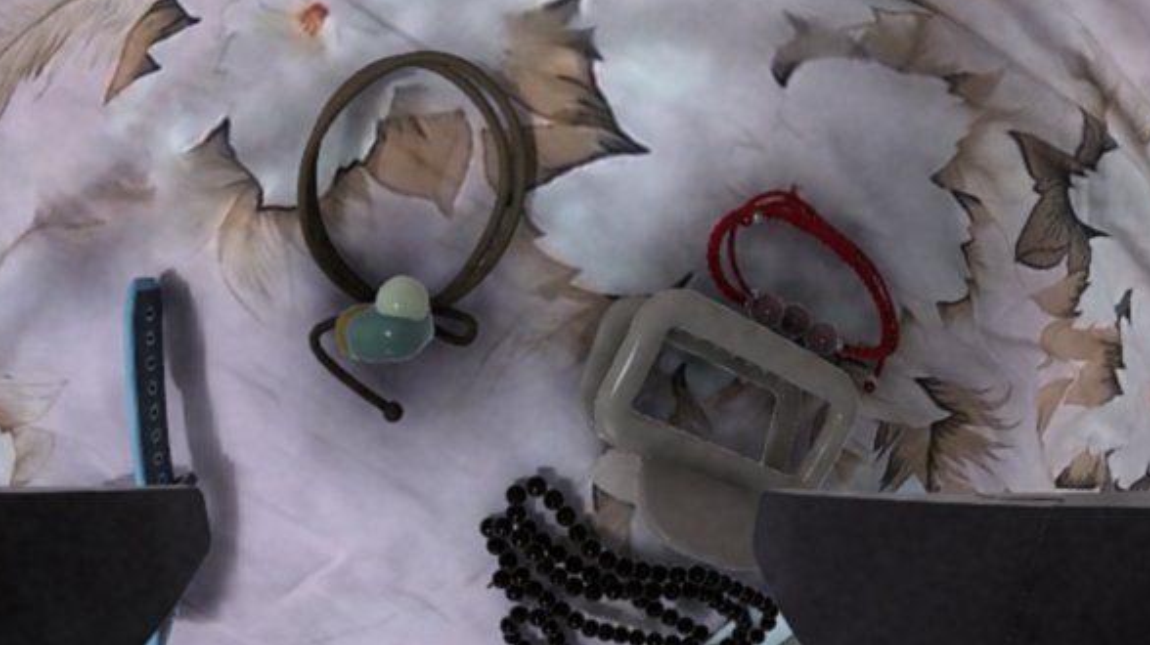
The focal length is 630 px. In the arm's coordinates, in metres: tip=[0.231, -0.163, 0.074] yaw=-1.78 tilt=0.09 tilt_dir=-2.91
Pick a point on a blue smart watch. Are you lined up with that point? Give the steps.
Blue smart watch: pixel (145, 464)
Spot straight below the gripper: (481, 377)
Offset right in the picture ≈ -0.084 m
Offset up in the picture ≈ -0.014 m
Picture right, in the arm's axes = (cos(yaw), sin(yaw)) = (cos(-1.78), sin(-1.78)) = (-0.208, -0.978)
Picture up, in the arm's axes = (-sin(yaw), cos(yaw)) = (0.978, -0.208)
Move = offset right × picture right + offset up × picture up = -0.084 × (-0.208, -0.978) + (-0.014) × (0.978, -0.208) = (0.004, 0.085) m
Goal = tip + move = (0.231, -0.163) + (0.004, 0.085) = (0.235, -0.078) m
Distance to move = √(0.004² + 0.085²) = 0.085 m
Lined up (within 0.02 m)? 0.085 ≥ 0.02, so no
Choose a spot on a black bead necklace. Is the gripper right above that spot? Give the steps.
Black bead necklace: pixel (515, 499)
Spot straight below the gripper: (481, 377)
Offset right in the picture ≈ 0.009 m
Offset up in the picture ≈ -0.032 m
Picture right, in the arm's axes = (cos(yaw), sin(yaw)) = (cos(-1.78), sin(-1.78)) = (-0.208, -0.978)
Picture up, in the arm's axes = (-sin(yaw), cos(yaw)) = (0.978, -0.208)
Move = offset right × picture right + offset up × picture up = 0.009 × (-0.208, -0.978) + (-0.032) × (0.978, -0.208) = (-0.033, -0.002) m
Goal = tip + move = (0.231, -0.163) + (-0.033, -0.002) = (0.198, -0.165) m
Distance to move = √((-0.033)² + (-0.002)²) = 0.033 m
Lined up (within 0.02 m)? 0.033 ≥ 0.02, so no
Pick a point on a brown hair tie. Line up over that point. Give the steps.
Brown hair tie: pixel (403, 335)
Spot straight below the gripper: (481, 377)
Offset right in the picture ≈ -0.015 m
Offset up in the picture ≈ 0.016 m
Picture right, in the arm's axes = (cos(yaw), sin(yaw)) = (cos(-1.78), sin(-1.78)) = (-0.208, -0.978)
Picture up, in the arm's axes = (-sin(yaw), cos(yaw)) = (0.978, -0.208)
Move = offset right × picture right + offset up × picture up = -0.015 × (-0.208, -0.978) + 0.016 × (0.978, -0.208) = (0.019, 0.011) m
Goal = tip + move = (0.231, -0.163) + (0.019, 0.011) = (0.250, -0.152) m
Distance to move = √(0.019² + 0.011²) = 0.022 m
Lined up to begin with (within 0.02 m)? 0.022 ≥ 0.02, so no
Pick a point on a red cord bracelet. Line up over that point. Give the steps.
Red cord bracelet: pixel (771, 311)
Spot straight below the gripper: (481, 377)
Offset right in the picture ≈ 0.073 m
Offset up in the picture ≈ 0.019 m
Picture right, in the arm's axes = (cos(yaw), sin(yaw)) = (cos(-1.78), sin(-1.78)) = (-0.208, -0.978)
Picture up, in the arm's axes = (-sin(yaw), cos(yaw)) = (0.978, -0.208)
Move = offset right × picture right + offset up × picture up = 0.073 × (-0.208, -0.978) + 0.019 × (0.978, -0.208) = (0.003, -0.075) m
Goal = tip + move = (0.231, -0.163) + (0.003, -0.075) = (0.234, -0.238) m
Distance to move = √(0.003² + (-0.075)²) = 0.075 m
Lined up to begin with (within 0.02 m)? 0.075 ≥ 0.02, so no
